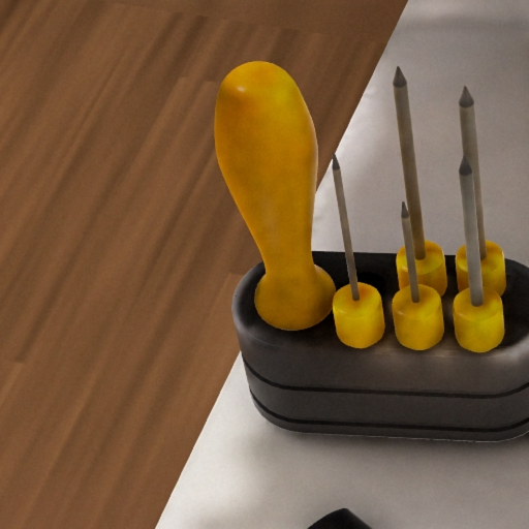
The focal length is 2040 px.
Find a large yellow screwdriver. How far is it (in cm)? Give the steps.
Position in the image: (266, 142)
Edges: (235, 202), (316, 189)
Apparent size = sqrt((316 - 235)^2 + (202 - 189)^2) = 82 px
True size: about 2.4 cm
Depth = focal length * true size / apparent size = 2040 * 2.4 / 82 = 59.7 cm
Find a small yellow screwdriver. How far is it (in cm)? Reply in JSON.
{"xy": [414, 313], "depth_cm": 60.8}
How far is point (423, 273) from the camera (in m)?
0.620
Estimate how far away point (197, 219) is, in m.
1.727
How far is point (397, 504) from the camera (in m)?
0.637
